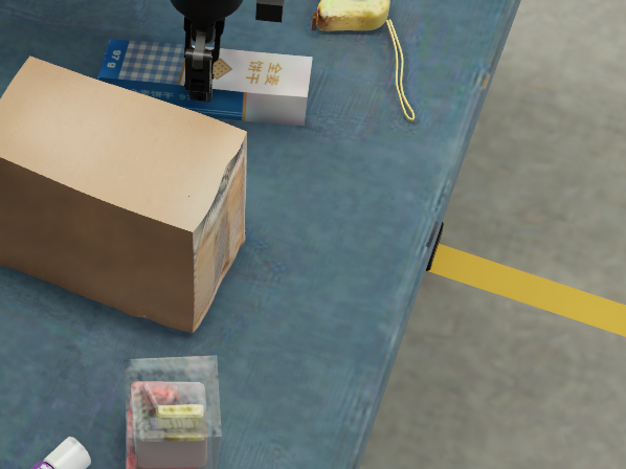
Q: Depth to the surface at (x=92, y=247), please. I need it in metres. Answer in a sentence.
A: The distance from the camera to the surface at (x=92, y=247) is 2.3 m.
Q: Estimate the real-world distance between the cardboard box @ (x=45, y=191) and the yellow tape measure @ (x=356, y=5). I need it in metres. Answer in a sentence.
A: A string stretched from the cardboard box @ (x=45, y=191) to the yellow tape measure @ (x=356, y=5) would measure 0.4 m.
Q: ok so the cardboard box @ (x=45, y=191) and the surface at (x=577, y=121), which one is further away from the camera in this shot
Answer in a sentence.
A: For the cardboard box @ (x=45, y=191) versus the surface at (x=577, y=121), the deeper object is the surface at (x=577, y=121).
